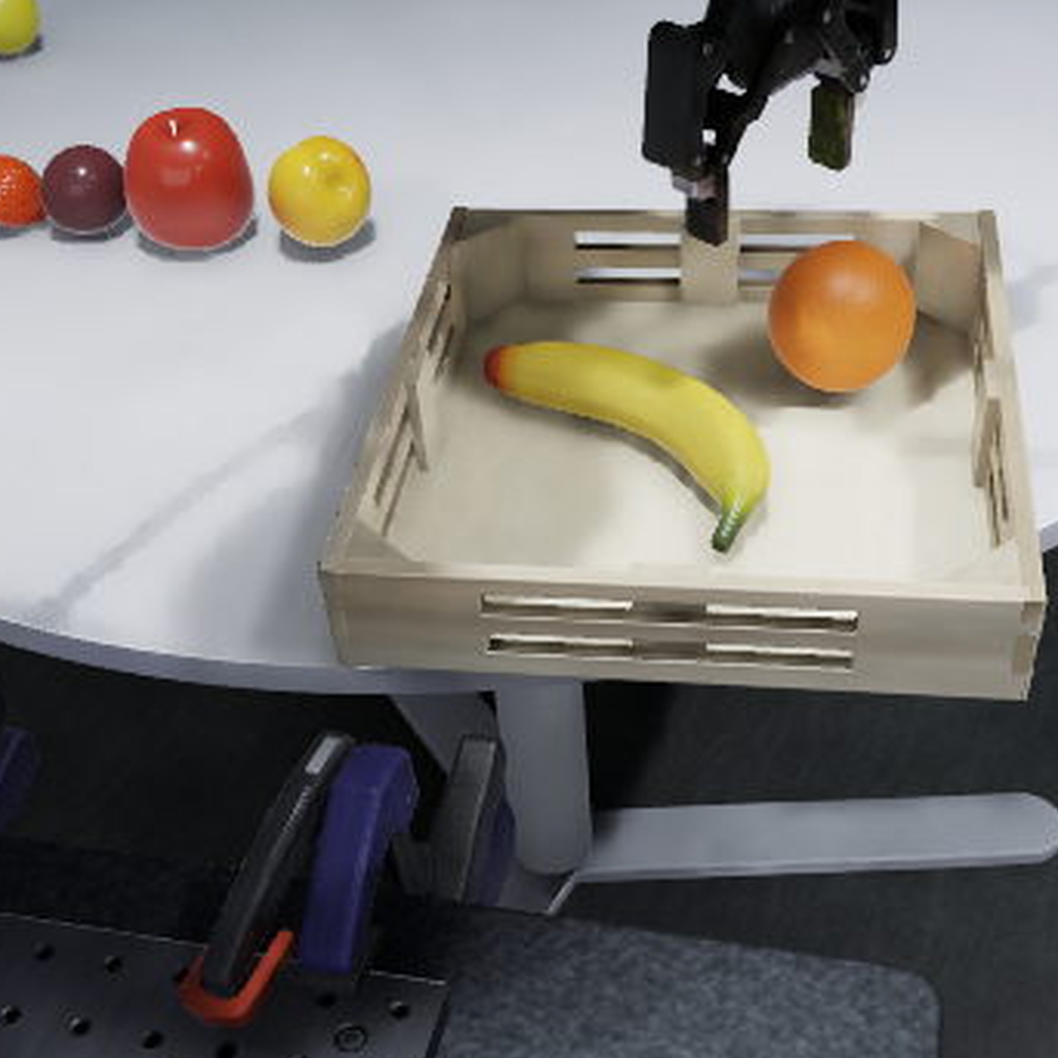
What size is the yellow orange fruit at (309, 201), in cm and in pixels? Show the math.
Physical size ≈ 5.9 cm
Edges: (283, 228), (357, 154)
Size in pixels = sqrt((357 - 283)^2 + (228 - 154)^2) = 105 px
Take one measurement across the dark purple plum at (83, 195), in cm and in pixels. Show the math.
Physical size ≈ 5.0 cm
Edges: (75, 145), (89, 233)
Size in pixels = sqrt((89 - 75)^2 + (233 - 145)^2) = 89 px
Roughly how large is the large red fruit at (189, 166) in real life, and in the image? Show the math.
Physical size ≈ 7.9 cm
Edges: (189, 108), (189, 249)
Size in pixels = 249 - 108 = 141 px
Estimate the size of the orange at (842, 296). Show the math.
Physical size ≈ 7.0 cm
Edges: (842, 240), (842, 391)
Size in pixels = 391 - 240 = 151 px
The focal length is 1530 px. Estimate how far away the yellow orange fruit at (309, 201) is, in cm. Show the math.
Distance = focal length * physical size / size in pixels = 1530 * 5.9 / 105 = 86.0 cm
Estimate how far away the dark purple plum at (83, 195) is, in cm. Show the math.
Distance = focal length * physical size / size in pixels = 1530 * 5.0 / 89 = 86.0 cm
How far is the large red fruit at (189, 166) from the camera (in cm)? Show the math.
Distance = focal length * physical size / size in pixels = 1530 * 7.9 / 141 = 85.7 cm
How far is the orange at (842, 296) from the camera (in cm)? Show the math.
Distance = focal length * physical size / size in pixels = 1530 * 7.0 / 151 = 70.9 cm
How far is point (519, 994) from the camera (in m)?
0.51
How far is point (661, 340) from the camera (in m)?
0.80
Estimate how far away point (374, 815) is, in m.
0.51
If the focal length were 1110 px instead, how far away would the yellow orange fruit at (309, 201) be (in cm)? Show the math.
Distance = focal length * physical size / size in pixels = 1110 * 5.9 / 105 = 62.4 cm
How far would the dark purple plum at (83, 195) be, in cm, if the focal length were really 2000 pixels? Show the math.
Distance = focal length * physical size / size in pixels = 2000 * 5.0 / 89 = 112.4 cm
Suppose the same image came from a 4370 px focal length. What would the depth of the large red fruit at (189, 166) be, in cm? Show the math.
Distance = focal length * physical size / size in pixels = 4370 * 7.9 / 141 = 244.8 cm
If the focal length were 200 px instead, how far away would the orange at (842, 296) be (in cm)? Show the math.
Distance = focal length * physical size / size in pixels = 200 * 7.0 / 151 = 9.3 cm
